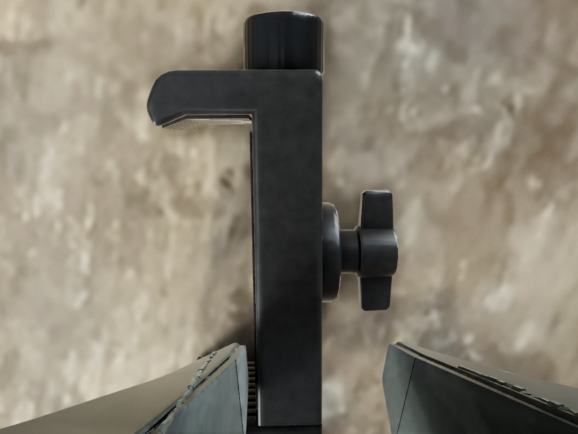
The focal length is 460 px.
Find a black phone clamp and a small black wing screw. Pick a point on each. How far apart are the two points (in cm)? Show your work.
Black phone clamp: pixel (284, 351), depth ≈ 9.4 cm
Small black wing screw: pixel (379, 256), depth ≈ 10.1 cm
Offset across the image ≈ 2.8 cm
Depth offset = 10.1 - 9.4 = 0.7 cm
Distance = √(offset across the image² + depth offset²) = √(2.8² + 0.7²) = 2.9 cm
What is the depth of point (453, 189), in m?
0.121
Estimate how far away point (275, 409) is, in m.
0.096
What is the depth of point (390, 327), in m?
0.127
